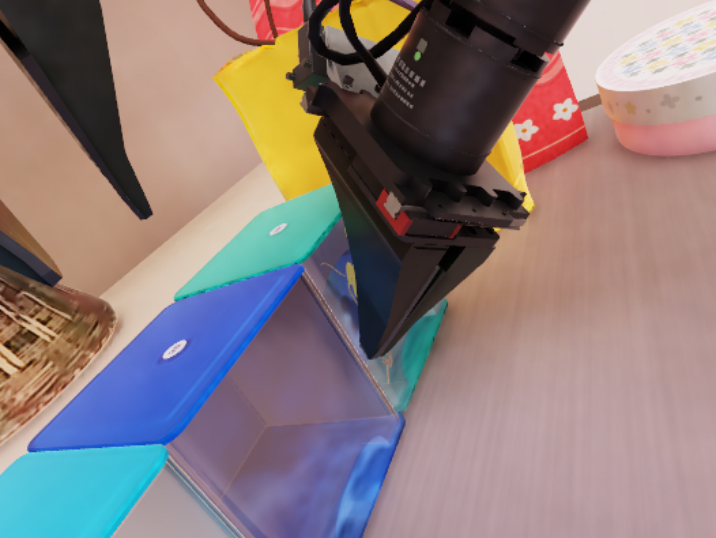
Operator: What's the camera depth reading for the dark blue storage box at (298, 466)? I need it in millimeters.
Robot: 232 mm
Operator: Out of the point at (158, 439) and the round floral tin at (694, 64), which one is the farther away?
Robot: The round floral tin at (694, 64)
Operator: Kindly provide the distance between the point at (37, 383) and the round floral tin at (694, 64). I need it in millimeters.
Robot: 617 mm
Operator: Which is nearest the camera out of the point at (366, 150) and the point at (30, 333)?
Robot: The point at (366, 150)
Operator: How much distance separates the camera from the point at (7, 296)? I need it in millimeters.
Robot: 521 mm
